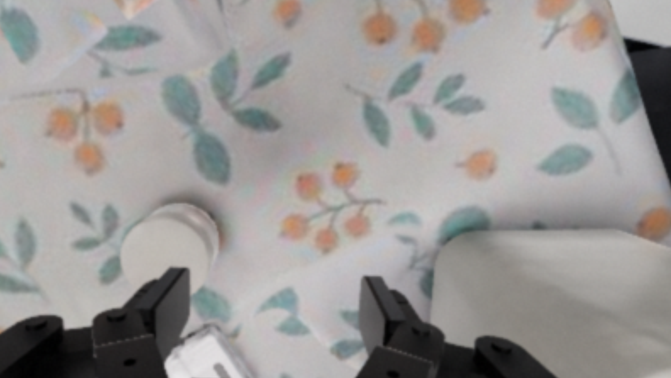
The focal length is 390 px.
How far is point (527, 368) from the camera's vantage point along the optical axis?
0.315 ft

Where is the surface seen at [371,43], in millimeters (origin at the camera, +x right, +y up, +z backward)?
(19, 88, -239)

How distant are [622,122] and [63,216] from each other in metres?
0.365

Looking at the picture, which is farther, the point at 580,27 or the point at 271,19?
the point at 580,27

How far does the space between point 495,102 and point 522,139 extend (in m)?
0.030

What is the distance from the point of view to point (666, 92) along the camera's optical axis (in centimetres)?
43.8

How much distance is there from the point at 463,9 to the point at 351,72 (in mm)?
74

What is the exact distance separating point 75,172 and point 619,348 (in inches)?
11.30

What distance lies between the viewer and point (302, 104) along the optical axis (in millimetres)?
242

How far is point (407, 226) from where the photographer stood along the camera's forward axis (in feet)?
0.877

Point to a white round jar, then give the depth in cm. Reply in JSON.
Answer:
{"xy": [178, 209], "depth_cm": 22.9}

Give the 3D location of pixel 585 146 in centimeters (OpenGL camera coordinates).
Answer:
(15.5, 2.7, -27.0)

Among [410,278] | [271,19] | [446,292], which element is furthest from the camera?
[410,278]

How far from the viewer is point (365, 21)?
236mm

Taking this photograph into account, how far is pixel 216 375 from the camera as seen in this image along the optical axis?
256 millimetres

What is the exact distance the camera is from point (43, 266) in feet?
0.796

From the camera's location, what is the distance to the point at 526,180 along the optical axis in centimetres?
27.0
